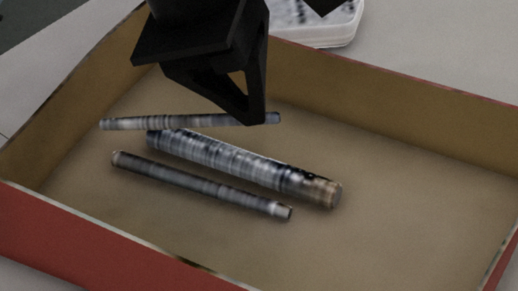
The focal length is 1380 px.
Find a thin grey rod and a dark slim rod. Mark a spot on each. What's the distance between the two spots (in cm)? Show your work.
Thin grey rod: pixel (118, 125), depth ≈ 94.5 cm
Dark slim rod: pixel (138, 167), depth ≈ 99.1 cm
Difference in the image plane ≈ 3.3 cm
Depth difference = 99.1 − 94.5 = 4.6 cm
Total distance = √(difference in the image plane² + depth difference²) = √(3.3² + 4.6²) = 5.7 cm
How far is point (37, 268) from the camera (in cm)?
93.3
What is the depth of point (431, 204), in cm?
97.4
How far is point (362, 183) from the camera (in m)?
0.99
